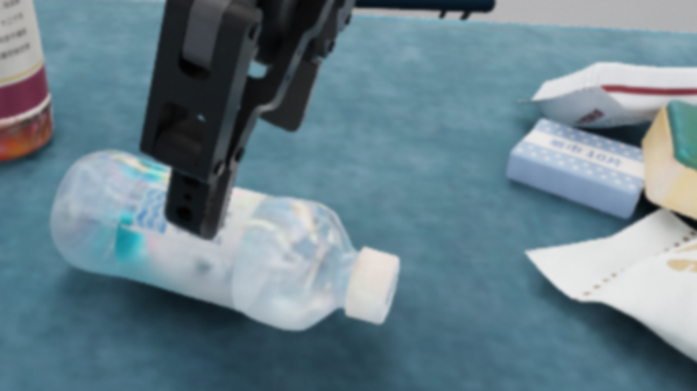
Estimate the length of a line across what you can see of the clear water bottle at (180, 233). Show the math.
Physical span ≈ 13.8 cm
Edges: (54, 199), (349, 279)
Apparent span = √((349 − 54)² + (279 − 199)²) = 306 px
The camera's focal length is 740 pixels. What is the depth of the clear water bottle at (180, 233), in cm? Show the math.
Depth = focal length × physical span ÷ apparent span = 740 × 13.8 ÷ 306 = 33.4 cm
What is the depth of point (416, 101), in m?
0.531
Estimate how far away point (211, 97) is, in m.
0.212
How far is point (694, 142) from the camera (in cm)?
39.5
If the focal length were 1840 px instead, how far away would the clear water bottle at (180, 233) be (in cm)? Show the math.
Depth = focal length × physical span ÷ apparent span = 1840 × 13.8 ÷ 306 = 83.0 cm
